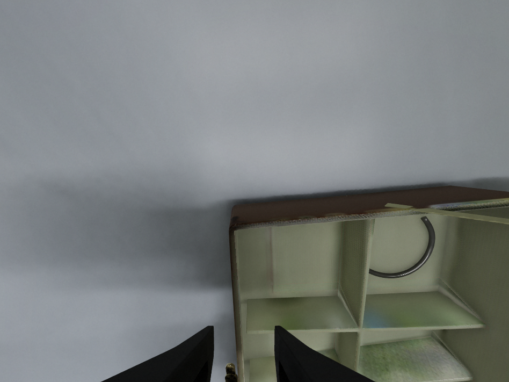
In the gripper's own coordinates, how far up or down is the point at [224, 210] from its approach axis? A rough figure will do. 5 centimeters up
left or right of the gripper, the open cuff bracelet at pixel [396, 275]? Right
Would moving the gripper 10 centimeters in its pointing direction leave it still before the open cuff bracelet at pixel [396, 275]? No
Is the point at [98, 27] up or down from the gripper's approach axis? Up
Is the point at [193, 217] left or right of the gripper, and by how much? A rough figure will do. 4 centimeters left
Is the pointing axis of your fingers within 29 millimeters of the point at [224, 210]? No
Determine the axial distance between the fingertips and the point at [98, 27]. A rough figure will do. 6 centimeters
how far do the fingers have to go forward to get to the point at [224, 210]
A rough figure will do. 8 centimeters
